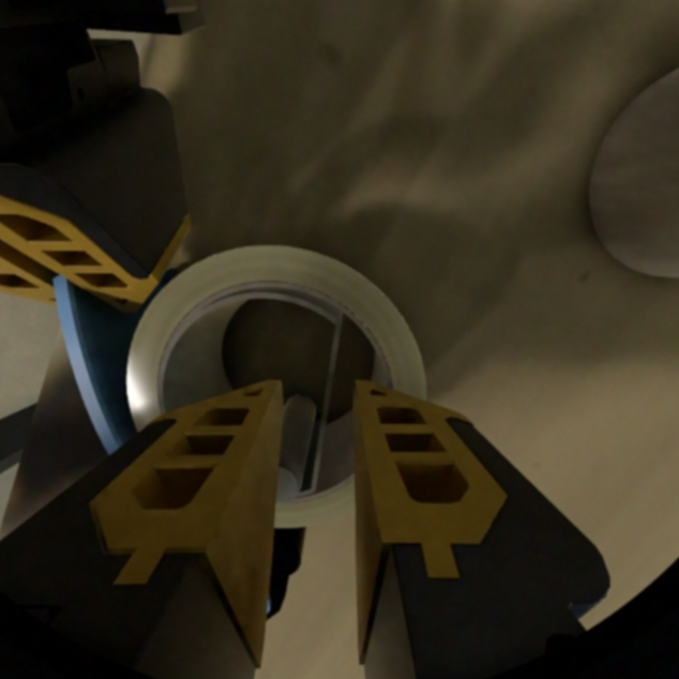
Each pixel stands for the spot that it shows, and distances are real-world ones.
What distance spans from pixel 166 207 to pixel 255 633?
0.11m

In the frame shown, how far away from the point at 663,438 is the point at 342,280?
0.19 metres

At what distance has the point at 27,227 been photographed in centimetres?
6.7

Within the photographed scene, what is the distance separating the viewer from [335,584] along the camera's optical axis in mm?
187

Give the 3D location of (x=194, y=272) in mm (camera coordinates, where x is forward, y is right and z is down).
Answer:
(90, -46, -22)

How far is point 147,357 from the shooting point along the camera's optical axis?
0.319ft

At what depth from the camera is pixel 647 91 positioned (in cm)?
11.0

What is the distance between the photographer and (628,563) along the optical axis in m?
0.18

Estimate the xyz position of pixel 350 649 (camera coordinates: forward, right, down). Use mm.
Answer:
(201, 7, 199)

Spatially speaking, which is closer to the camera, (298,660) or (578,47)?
(578,47)

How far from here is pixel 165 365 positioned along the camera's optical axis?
95 mm

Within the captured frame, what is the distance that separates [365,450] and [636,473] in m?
0.19

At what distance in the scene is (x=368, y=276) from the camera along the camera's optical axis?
13.7 centimetres

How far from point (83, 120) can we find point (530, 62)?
15.6 cm

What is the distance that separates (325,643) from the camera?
7.88 inches

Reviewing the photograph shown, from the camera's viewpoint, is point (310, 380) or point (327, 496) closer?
point (327, 496)

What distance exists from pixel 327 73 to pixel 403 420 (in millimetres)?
138

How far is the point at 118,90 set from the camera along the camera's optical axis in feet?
0.24

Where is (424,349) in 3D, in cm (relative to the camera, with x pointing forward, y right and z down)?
(14.6, 4.2, 0.4)

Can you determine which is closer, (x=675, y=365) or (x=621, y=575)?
(x=675, y=365)

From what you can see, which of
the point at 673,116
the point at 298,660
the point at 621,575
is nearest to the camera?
the point at 673,116

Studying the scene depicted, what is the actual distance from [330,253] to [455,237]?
57 millimetres

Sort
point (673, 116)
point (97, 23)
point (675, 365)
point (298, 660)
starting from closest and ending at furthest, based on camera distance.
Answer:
point (97, 23) → point (673, 116) → point (675, 365) → point (298, 660)
